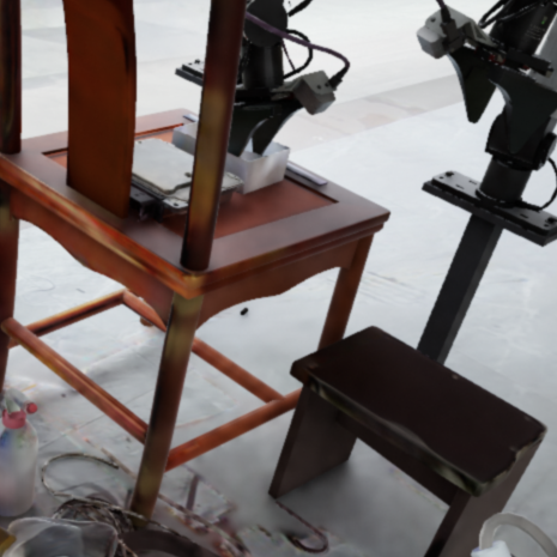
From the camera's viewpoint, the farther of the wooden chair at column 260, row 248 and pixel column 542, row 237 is pixel column 542, row 237.
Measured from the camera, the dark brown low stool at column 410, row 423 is 1.115 meters away.
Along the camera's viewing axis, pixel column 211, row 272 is 0.991 meters out.
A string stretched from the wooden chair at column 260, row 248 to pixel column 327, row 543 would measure 0.471 meters.
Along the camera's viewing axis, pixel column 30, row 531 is 0.953 meters out.
